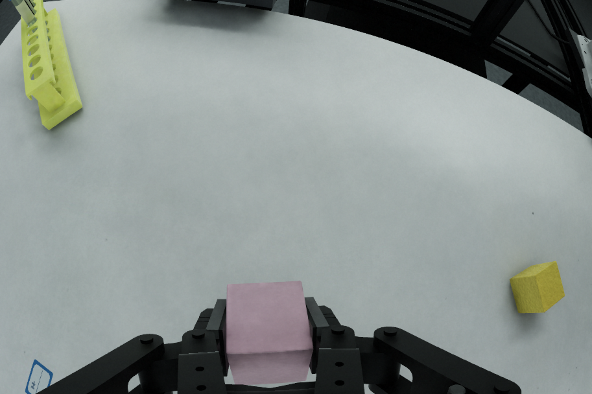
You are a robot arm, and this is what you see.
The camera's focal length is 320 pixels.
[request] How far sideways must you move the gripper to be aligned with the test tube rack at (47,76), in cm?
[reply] 19.9 cm to the left
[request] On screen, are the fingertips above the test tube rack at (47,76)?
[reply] no
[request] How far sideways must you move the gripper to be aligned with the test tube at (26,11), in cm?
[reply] 26.6 cm to the left
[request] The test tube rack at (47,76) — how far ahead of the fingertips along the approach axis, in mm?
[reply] 98 mm
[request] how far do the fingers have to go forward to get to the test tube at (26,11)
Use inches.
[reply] 4.5 in
